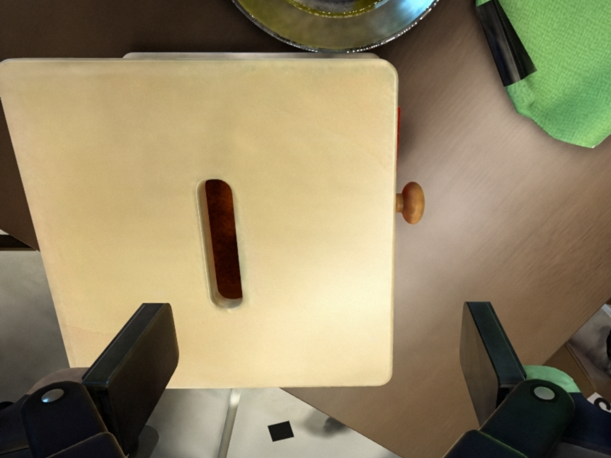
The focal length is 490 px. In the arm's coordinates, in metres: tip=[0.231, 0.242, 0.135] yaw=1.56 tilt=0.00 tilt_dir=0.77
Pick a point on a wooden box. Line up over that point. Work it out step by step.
Wooden box: at (179, 112)
Where the gripper would land: (331, 247)
Gap right in the picture ≈ -0.058 m
Gap up in the picture ≈ 0.056 m
Picture right, in the arm's axes = (cos(yaw), sin(yaw)) = (cos(1.56), sin(1.56)) = (0.011, 1.000)
Picture up, in the arm's axes = (-sin(yaw), cos(yaw)) = (-1.000, 0.011)
Move = gap right × picture right + gap up × picture up = -0.058 × (0.011, 1.000) + 0.056 × (-1.000, 0.011) = (-0.057, -0.057) m
Target = tip + move = (0.231, 0.242) + (-0.057, -0.057) = (0.174, 0.185) m
Length of the move = √((-0.057)² + (-0.057)²) = 0.081 m
Already lined up (within 0.02 m)? 0.081 ≥ 0.02, so no
